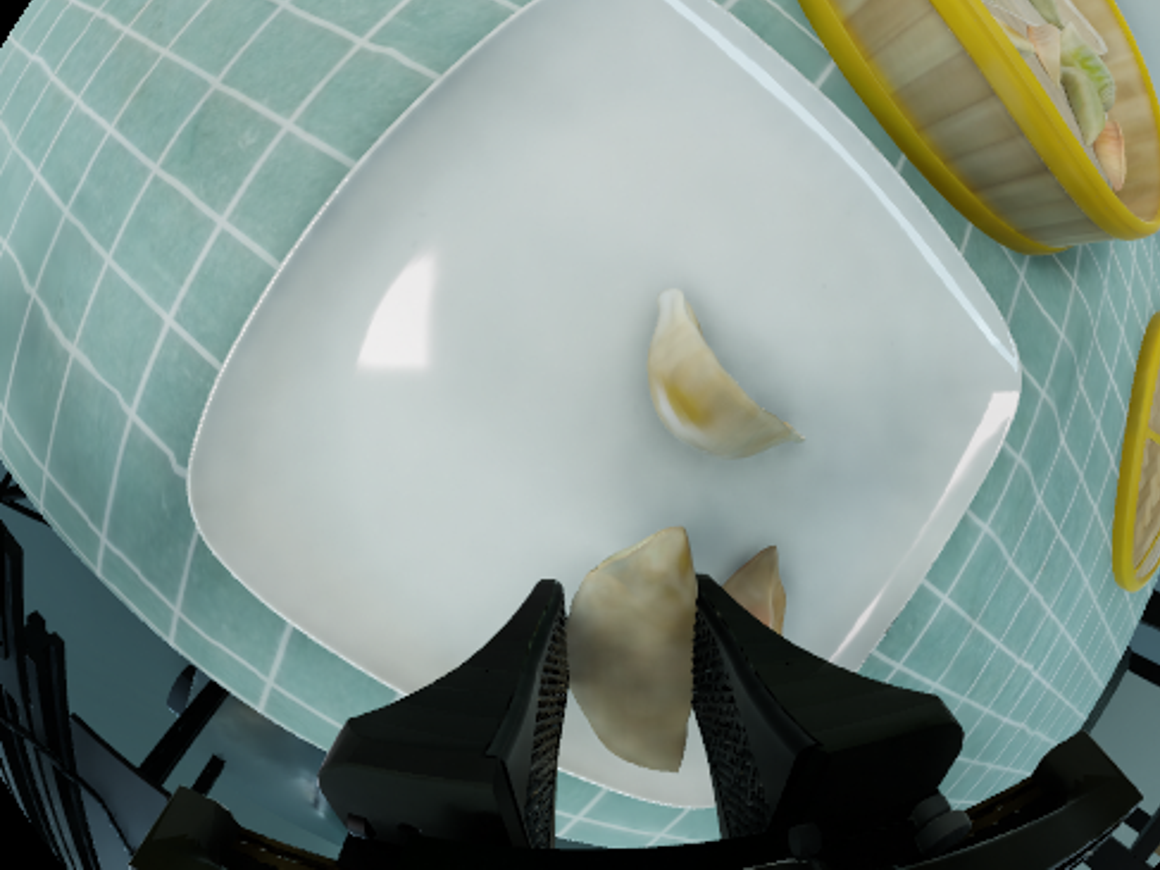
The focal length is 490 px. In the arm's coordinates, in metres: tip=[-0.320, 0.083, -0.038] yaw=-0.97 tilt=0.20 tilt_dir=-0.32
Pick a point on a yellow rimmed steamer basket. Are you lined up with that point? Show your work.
Yellow rimmed steamer basket: at (880, 15)
Going straight down, the gripper lands at: (598, 554)
Offset right in the image ≈ 0.104 m
Offset up in the image ≈ 0.187 m
Image right, in the arm's axes = (cos(yaw), sin(yaw)) = (cos(-0.97), sin(-0.97)) = (0.565, -0.825)
Image up, in the arm's axes = (-sin(yaw), cos(yaw)) = (0.825, 0.565)
Move = offset right × image right + offset up × image up = 0.104 × (0.565, -0.825) + 0.187 × (0.825, 0.565) = (0.213, 0.020) m
Target = tip + move = (-0.320, 0.083) + (0.213, 0.020) = (-0.107, 0.103) m
Distance to move = √(0.213² + 0.020²) = 0.214 m
Lined up (within 0.02 m)? 0.214 ≥ 0.02, so no
